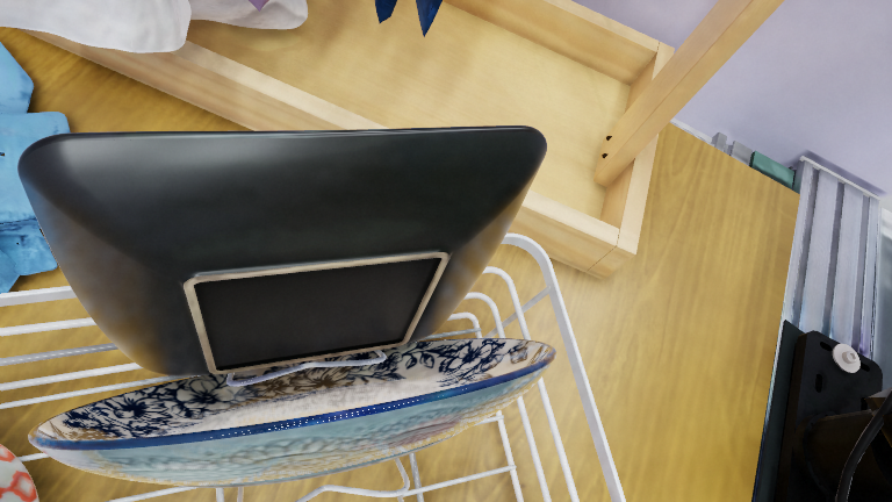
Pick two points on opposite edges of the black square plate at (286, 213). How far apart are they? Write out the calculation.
Actual size ≈ 17.6 cm
Edge pixels: (53, 255), (498, 248)
Size in pixels = √((498 − 53)² + (255 − 248)²) = 445 px
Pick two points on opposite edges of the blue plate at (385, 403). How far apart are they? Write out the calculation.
Actual size ≈ 15.5 cm
Edge pixels: (53, 458), (536, 383)
Size in pixels = √((536 − 53)² + (458 − 383)²) = 489 px
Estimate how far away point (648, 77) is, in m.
0.507
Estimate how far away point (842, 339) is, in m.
0.492
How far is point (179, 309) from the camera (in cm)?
22.2
